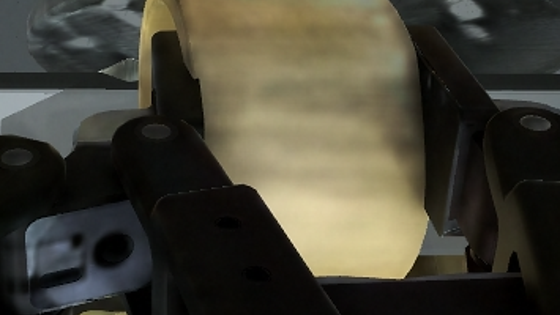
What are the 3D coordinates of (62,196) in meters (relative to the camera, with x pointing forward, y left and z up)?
(0.117, 0.028, -0.005)

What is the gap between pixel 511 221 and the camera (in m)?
0.109

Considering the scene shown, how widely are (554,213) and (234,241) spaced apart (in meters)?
0.035

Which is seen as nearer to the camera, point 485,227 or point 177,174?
point 177,174

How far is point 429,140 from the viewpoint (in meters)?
0.150

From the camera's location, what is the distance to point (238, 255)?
9.1 cm

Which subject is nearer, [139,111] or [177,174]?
[177,174]

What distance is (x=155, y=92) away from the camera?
0.144 metres

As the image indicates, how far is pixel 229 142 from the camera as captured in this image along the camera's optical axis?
143 millimetres

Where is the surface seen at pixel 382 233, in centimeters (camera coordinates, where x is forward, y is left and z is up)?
(15.5, -1.7, -1.2)

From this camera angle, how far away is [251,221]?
0.317ft

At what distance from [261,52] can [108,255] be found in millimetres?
45

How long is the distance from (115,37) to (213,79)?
0.797ft

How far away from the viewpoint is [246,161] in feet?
0.473

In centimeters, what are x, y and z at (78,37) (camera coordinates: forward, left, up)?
(37.6, 8.3, 5.0)

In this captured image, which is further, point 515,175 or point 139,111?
point 139,111

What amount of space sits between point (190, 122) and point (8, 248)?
0.105ft

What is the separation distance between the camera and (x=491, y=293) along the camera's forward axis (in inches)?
3.97

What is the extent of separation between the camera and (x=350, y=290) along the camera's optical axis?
0.100 meters

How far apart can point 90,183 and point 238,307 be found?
0.141ft

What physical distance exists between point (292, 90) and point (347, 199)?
0.064ft
